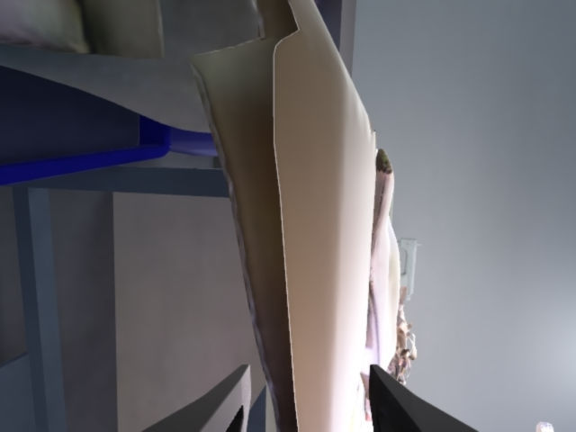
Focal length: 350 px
[request] What is the distance between the camera and the spot at <389, 199>, in m? Format: JSON
[reply] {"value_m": 0.557}
[request] Along the camera's optical axis, how much farther is the blue crate seen at <161, 132> than the spot at <111, 52>, in m? Format: JSON
[reply] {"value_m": 0.429}
[request] How far is the spot at <281, 93> from me, looking through this camera, in m? Format: JSON
[reply] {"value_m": 0.154}
